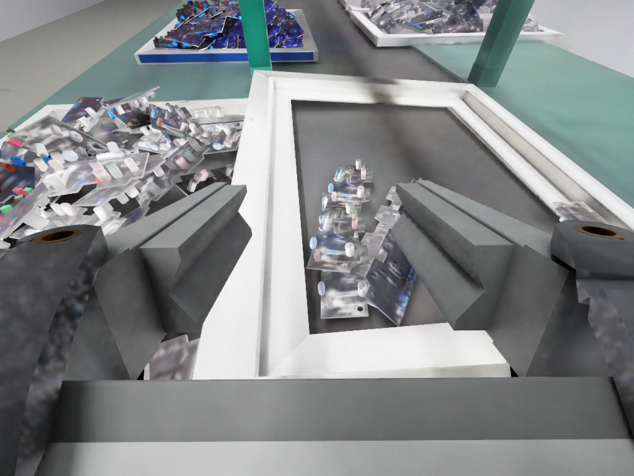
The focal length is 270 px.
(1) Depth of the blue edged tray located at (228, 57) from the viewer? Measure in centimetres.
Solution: Around 56.9 centimetres.
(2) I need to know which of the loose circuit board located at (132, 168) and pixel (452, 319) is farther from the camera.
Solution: The loose circuit board located at (132, 168).
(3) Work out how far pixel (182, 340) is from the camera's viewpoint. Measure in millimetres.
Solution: Around 154 millimetres.
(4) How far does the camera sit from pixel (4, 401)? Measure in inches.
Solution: Around 0.7 inches.
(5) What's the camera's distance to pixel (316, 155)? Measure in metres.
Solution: Around 0.351 metres.
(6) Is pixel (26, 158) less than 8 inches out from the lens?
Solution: No.
